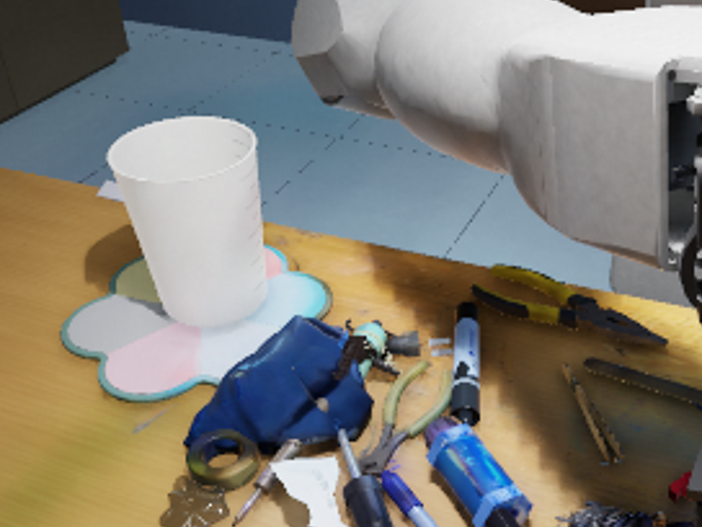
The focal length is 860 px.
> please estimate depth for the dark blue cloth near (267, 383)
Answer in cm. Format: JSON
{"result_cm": 59.3}
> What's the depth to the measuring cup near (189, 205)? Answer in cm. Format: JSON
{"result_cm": 62.0}
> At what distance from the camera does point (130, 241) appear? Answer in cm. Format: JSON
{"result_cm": 82.1}
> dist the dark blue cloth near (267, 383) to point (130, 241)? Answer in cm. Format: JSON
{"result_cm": 28.9}
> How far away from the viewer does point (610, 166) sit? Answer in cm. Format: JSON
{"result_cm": 35.8}
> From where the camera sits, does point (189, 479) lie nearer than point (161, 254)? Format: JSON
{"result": true}
